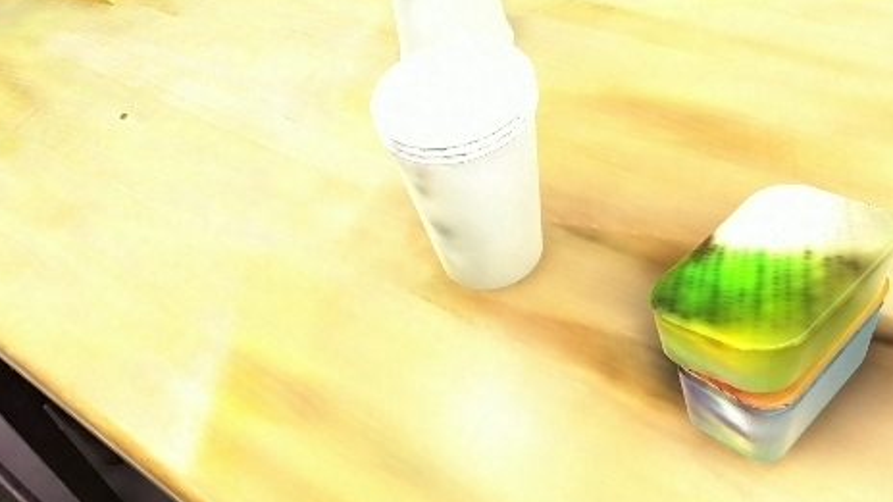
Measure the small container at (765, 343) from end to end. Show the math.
Physical span: about 9.2 cm
Endpoints: (695, 376), (850, 198)
Span in pixels = sqrt((850 - 695)^2 + (376 - 198)^2) = 236 px
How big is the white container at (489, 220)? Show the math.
Physical span: about 12.6 cm
Endpoints: (427, 46), (536, 264)
Span in pixels = sqrt((536 - 427)^2 + (264 - 46)^2) = 244 px
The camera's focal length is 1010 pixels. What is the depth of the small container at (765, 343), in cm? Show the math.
Depth = focal length * physical span / span in pixels = 1010 * 9.2 / 236 = 39.4 cm
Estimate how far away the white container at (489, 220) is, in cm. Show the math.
Depth = focal length * physical span / span in pixels = 1010 * 12.6 / 244 = 52.2 cm
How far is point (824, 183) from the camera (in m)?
0.519
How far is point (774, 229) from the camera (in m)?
0.397
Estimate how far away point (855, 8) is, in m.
0.600
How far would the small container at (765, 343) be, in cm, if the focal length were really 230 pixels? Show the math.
Depth = focal length * physical span / span in pixels = 230 * 9.2 / 236 = 9.0 cm
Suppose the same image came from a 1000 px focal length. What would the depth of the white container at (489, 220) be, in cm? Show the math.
Depth = focal length * physical span / span in pixels = 1000 * 12.6 / 244 = 51.6 cm
